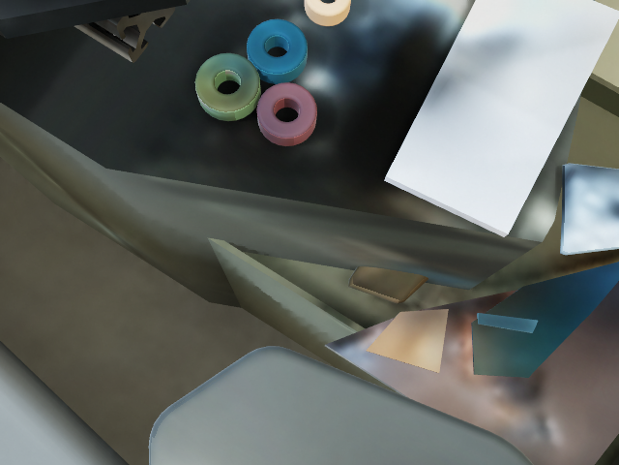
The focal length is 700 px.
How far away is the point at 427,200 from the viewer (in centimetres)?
40.9

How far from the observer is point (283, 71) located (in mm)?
410

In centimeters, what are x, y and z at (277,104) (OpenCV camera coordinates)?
(-1.9, -7.4, 40.9)

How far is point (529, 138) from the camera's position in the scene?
16.28 inches

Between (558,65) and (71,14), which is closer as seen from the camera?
(71,14)

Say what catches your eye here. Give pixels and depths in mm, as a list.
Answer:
- pink toy ring (291, 96): 408 mm
- flat white board (451, 144): 411 mm
- light green toy ring (238, 105): 405 mm
- blue toy ring (288, 69): 411 mm

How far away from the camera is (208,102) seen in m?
0.405

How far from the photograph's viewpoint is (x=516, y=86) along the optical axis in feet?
1.382

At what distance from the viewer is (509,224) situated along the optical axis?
400mm

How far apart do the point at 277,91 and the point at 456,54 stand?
112 mm

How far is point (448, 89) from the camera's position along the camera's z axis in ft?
1.376

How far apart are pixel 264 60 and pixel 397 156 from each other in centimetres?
9.6

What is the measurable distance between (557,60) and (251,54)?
0.184m

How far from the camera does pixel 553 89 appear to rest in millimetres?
421

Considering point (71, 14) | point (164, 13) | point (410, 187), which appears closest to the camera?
point (71, 14)

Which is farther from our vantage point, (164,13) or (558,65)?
(558,65)

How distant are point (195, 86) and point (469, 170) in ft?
0.544

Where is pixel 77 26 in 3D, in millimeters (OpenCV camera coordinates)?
(-63, -55, 190)
